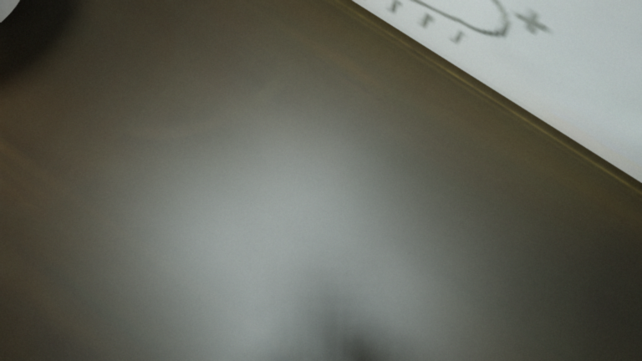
Tell me how far into the scene the point at (15, 0) sits, measured from the camera.
It's 24.1 cm away.
Tell me how far into the scene the point at (12, 5) sits, measured from the camera.
It's 24.1 cm away.
Tell me how far into the scene the point at (6, 7) sits, measured from the camera.
It's 23.6 cm away.
How much is the distance from the point at (6, 7) to the point at (15, 0)?
roughly 0.7 cm
